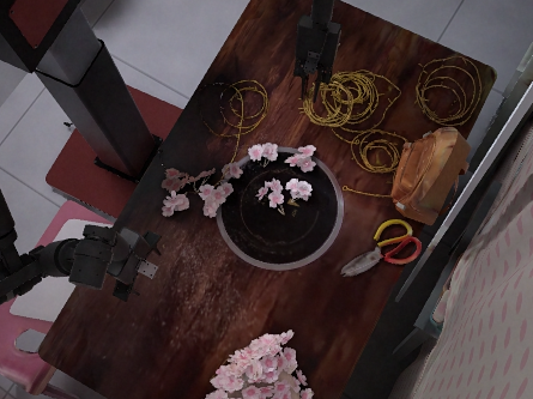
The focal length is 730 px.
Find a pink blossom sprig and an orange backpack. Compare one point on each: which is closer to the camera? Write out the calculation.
Pink blossom sprig: at (270, 151), depth ≈ 183.6 cm
Orange backpack: at (423, 191), depth ≈ 161.0 cm
Compare the depths: 161.0 < 183.6
Answer: orange backpack
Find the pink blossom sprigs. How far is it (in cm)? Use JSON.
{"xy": [301, 191], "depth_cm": 178.5}
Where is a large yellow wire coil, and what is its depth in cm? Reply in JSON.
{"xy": [355, 74], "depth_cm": 191.2}
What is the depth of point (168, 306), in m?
1.745
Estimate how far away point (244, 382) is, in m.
1.563
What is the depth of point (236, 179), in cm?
184.7
